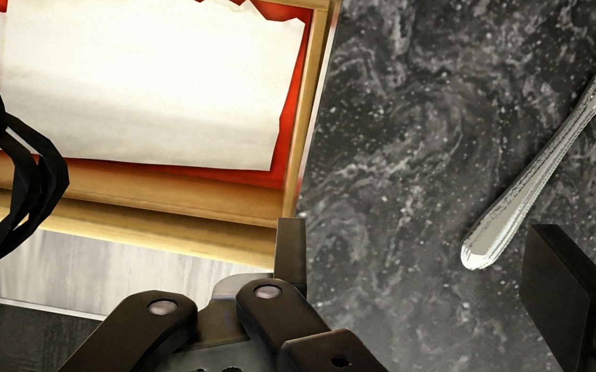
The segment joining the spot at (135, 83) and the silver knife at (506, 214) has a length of 26.6 cm.
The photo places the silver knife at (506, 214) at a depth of 33.4 cm.
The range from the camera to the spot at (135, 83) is 45.9 cm.
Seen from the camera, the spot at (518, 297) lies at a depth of 36.6 cm.
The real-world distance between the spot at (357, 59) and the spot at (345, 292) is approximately 13.0 cm.
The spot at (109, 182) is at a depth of 45.8 cm.
